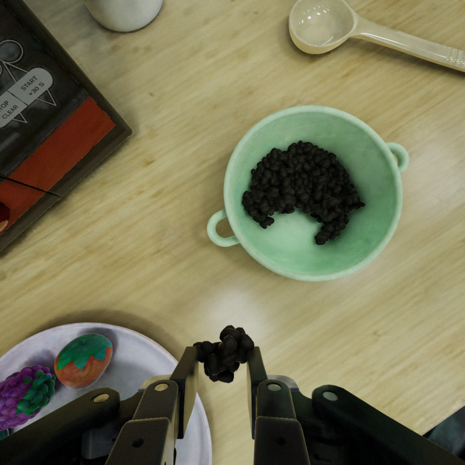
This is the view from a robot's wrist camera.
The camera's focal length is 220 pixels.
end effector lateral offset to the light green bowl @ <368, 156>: right: 13.6cm
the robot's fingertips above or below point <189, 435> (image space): above
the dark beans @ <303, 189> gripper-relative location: right: 8.0cm, up: 13.3cm, forward: 9.4cm
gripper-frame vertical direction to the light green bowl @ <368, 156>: up
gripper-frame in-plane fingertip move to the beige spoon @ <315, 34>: right: 10.2cm, up: 31.9cm
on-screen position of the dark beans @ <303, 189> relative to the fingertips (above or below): above
